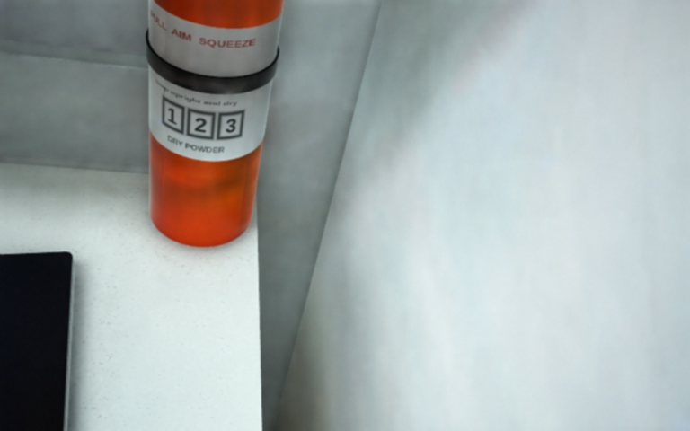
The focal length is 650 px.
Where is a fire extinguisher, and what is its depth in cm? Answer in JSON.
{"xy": [215, 174], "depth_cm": 45.9}
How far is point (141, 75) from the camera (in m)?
0.498
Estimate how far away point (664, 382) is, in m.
0.167
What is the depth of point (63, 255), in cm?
45.0
